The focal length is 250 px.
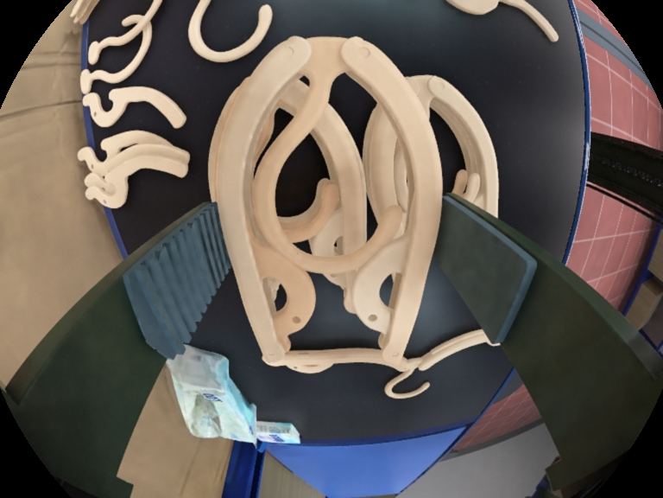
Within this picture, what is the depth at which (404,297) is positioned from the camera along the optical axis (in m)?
0.088

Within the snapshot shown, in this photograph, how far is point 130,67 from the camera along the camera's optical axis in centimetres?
9.0

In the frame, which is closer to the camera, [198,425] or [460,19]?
[460,19]

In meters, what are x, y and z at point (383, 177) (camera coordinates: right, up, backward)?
(0.024, 0.033, -0.111)

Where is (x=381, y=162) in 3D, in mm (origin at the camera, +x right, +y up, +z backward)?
(23, 40, -107)

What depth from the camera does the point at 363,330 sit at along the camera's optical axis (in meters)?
0.188

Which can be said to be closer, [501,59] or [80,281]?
[501,59]

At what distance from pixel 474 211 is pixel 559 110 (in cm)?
15.5

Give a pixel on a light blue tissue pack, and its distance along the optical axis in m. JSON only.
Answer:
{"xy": [211, 408], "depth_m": 0.186}

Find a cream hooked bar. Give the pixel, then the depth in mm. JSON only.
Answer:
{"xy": [137, 163], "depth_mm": 113}

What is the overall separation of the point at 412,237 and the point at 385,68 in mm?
53

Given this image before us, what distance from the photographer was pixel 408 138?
0.064 meters

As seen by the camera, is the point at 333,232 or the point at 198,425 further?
the point at 198,425

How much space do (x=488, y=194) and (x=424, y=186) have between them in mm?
73

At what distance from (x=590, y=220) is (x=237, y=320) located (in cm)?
176.0

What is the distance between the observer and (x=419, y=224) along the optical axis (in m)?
0.075

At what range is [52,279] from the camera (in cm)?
9.5

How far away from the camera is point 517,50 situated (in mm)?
88

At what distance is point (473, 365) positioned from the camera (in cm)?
21.9
